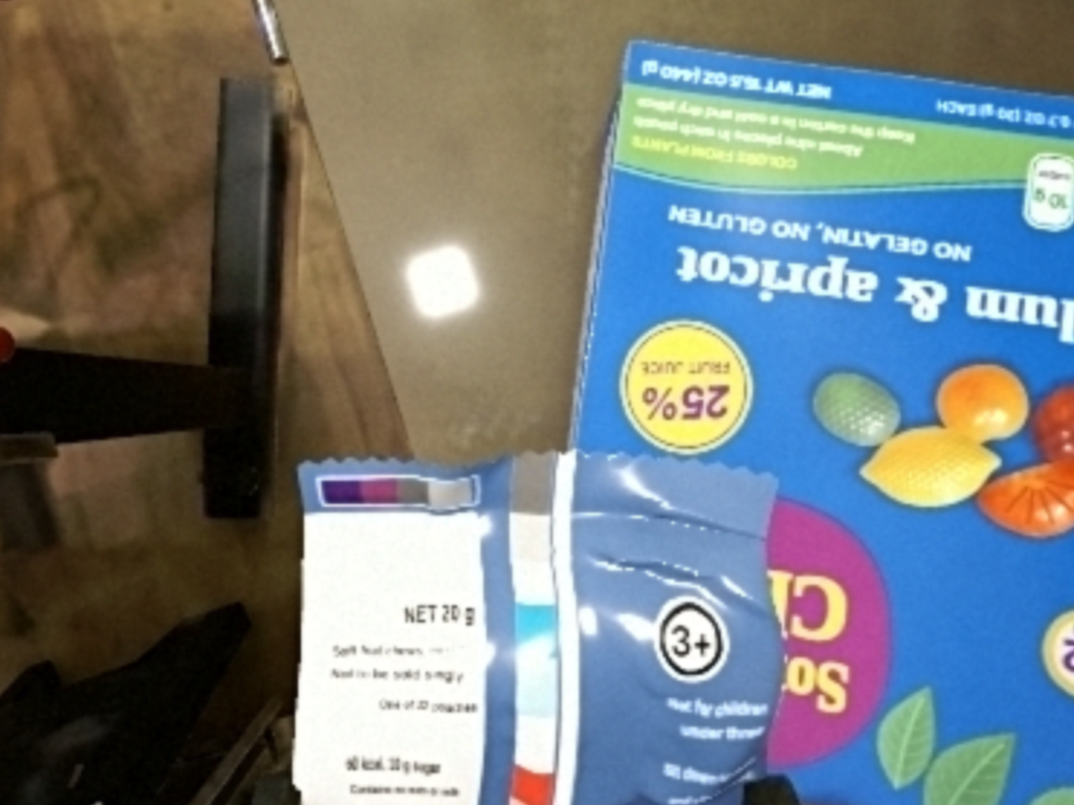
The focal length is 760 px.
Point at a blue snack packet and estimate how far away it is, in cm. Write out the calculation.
Location: (560, 618)
Endpoints: (301, 674), (784, 674)
Apparent size = 784 − 301 = 483 px
Physical size ≈ 6.6 cm
Distance from the camera = focal length × physical size ÷ apparent size = 760 × 6.6 ÷ 483 = 10.4 cm
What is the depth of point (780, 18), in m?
0.28
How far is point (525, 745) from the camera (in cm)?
10.2
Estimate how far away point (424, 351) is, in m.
0.27
